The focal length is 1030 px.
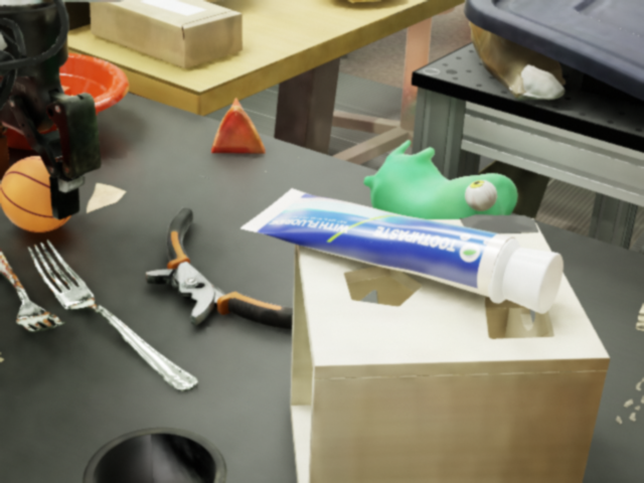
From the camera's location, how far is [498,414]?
0.50 meters

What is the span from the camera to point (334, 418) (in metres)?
0.49

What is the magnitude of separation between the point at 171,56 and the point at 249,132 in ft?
0.61

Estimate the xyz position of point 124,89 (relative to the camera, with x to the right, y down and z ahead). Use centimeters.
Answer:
(-19.1, -14.7, 99.5)

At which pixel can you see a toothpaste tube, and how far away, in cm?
[320,222], 55.9 cm

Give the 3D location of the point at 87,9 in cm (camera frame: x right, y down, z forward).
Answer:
(-27.7, -27.3, 121.5)

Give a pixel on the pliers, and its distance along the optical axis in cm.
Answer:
[212, 296], 75.7 cm

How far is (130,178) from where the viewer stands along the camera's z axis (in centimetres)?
94.3

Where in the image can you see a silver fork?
(27, 308)

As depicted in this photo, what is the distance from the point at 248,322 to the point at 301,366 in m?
0.12

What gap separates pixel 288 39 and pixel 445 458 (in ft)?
2.57

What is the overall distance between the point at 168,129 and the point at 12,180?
249 millimetres

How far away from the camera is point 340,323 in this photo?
508 millimetres

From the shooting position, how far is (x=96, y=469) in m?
0.61

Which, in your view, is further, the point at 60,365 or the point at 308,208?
the point at 60,365

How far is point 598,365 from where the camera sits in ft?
1.62

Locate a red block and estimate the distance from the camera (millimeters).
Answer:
(236, 139), 988 millimeters

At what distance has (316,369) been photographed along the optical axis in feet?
1.57

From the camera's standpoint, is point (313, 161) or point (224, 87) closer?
point (313, 161)

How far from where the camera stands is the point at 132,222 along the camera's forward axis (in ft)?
2.86

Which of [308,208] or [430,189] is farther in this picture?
[430,189]
